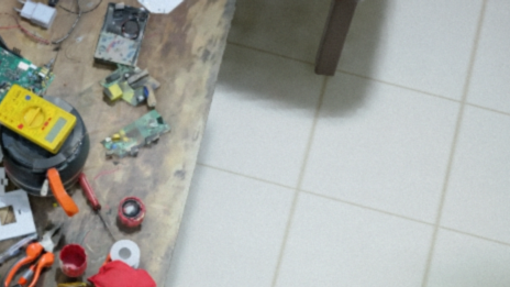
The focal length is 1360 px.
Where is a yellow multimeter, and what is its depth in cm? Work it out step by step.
Location: (13, 113)
Edges: (2, 100), (66, 136)
Span in pixels = √((66 − 2)² + (136 − 100)²) = 73 px
Physical span ≈ 13.5 cm
Distance = focal length × physical span / span in pixels = 1360 × 13.5 / 73 = 251.5 cm
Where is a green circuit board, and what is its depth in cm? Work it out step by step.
Location: (150, 129)
Edges: (105, 155), (164, 119)
Span in pixels = √((164 − 105)² + (155 − 119)²) = 69 px
Physical span ≈ 13.2 cm
Distance = focal length × physical span / span in pixels = 1360 × 13.2 / 69 = 260.2 cm
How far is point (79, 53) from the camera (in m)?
2.63
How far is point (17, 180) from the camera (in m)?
2.49
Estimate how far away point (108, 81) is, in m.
2.60
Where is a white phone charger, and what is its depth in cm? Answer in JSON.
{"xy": [39, 14], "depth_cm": 263.1}
